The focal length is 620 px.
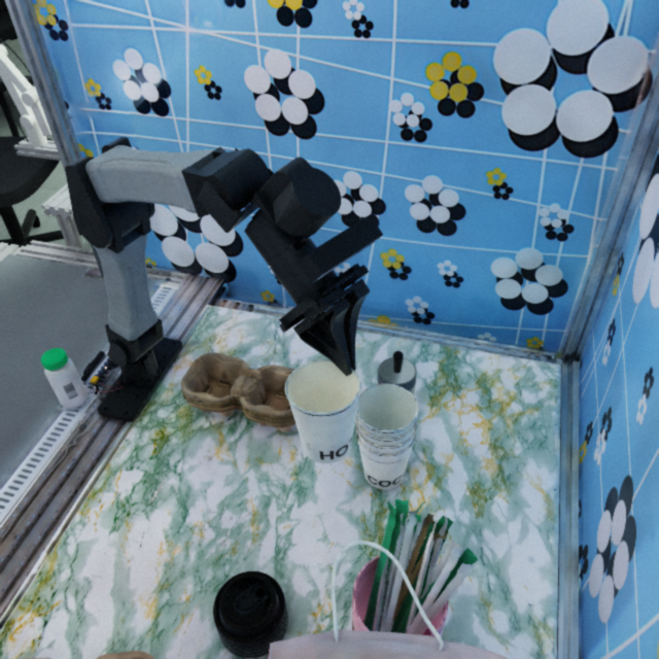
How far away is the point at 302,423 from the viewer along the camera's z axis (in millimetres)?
715

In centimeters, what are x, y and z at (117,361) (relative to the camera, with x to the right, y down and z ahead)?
(-36.1, 5.5, 105.5)

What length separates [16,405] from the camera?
1.10 meters

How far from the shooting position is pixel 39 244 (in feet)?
4.85

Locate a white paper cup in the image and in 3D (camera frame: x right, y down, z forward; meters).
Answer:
(322, 394), at (-0.008, 0.082, 0.777)

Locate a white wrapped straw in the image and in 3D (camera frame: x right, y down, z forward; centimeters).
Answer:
[408, 540], at (8.8, 23.6, 69.1)

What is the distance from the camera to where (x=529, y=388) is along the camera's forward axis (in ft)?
3.59

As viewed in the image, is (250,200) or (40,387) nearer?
(250,200)

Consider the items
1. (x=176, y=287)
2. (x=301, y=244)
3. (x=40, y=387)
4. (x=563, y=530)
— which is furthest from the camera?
(x=176, y=287)

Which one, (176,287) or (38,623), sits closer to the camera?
(38,623)

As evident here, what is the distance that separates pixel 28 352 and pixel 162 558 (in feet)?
1.79

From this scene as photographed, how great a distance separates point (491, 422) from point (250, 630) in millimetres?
517

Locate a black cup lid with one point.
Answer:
(236, 614)

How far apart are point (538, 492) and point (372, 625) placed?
13.85 inches

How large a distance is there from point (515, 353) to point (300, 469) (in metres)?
0.48

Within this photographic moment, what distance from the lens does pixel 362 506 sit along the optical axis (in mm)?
931

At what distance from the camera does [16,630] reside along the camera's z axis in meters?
0.81

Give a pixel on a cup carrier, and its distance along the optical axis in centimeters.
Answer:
[269,385], 106.3 centimeters

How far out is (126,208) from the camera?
32.92 inches

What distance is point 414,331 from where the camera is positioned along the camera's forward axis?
1.28 meters

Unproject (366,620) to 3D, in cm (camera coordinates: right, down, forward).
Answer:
(4.4, 34.7, 73.6)
